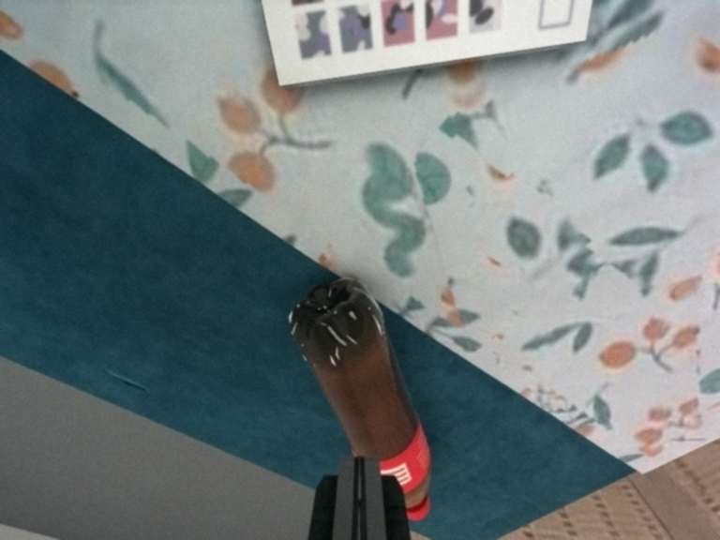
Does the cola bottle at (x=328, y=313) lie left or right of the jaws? Left!
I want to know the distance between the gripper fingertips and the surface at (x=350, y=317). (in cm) Distance is 8.9 centimetres.
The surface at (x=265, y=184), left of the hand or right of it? My answer: left.
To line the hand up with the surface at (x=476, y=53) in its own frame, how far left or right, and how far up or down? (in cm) In the gripper frame, pointing the fingers straight at the surface at (x=476, y=53) calls for a shift of 5.4 centimetres to the right and 15.7 centimetres up.
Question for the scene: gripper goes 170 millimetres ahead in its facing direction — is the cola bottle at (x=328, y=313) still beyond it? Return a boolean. False
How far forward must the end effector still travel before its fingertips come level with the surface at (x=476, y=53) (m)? About 0.086 metres along the axis.
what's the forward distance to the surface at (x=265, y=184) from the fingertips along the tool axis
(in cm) 11.4 centimetres more.
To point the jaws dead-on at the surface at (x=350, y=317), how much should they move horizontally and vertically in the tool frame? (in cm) You'd move 0.5 centimetres to the left and 2.6 centimetres up.
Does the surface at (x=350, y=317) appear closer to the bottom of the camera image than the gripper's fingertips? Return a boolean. False.
